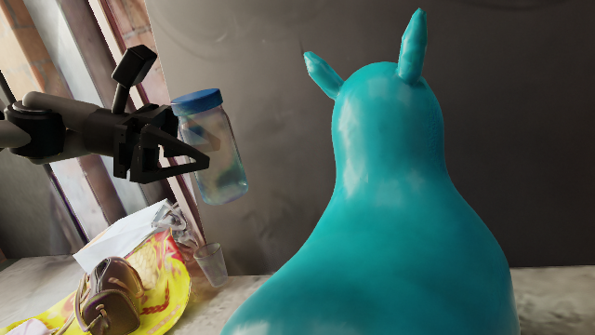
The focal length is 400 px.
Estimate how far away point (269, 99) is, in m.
0.84
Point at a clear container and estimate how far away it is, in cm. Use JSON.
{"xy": [213, 262], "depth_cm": 91.9}
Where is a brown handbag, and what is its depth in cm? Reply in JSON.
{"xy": [111, 295], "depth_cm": 84.0}
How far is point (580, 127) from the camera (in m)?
0.63
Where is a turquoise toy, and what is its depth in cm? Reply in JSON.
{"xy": [456, 276], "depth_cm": 36.4}
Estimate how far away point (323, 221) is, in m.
0.51
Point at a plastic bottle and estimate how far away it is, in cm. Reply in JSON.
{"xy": [211, 186], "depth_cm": 47.5}
